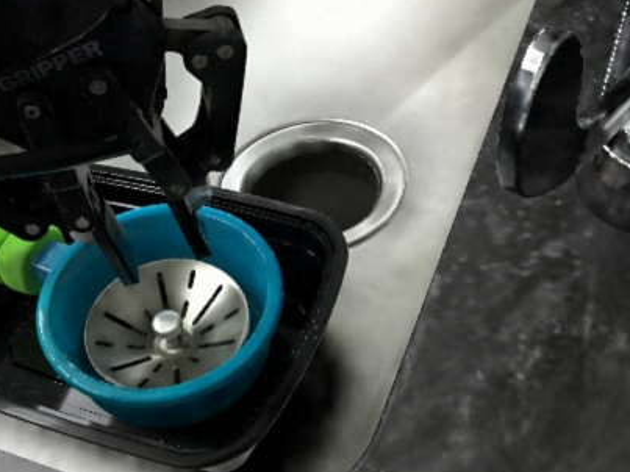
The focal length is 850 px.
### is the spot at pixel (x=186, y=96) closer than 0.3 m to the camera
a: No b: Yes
a: No

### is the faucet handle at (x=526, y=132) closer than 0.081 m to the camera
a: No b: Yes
a: No

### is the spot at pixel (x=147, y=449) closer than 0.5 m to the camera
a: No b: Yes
b: Yes

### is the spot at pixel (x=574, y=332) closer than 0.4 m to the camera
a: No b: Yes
b: Yes

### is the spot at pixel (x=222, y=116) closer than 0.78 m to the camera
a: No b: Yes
b: Yes

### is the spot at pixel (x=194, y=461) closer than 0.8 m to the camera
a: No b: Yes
b: Yes

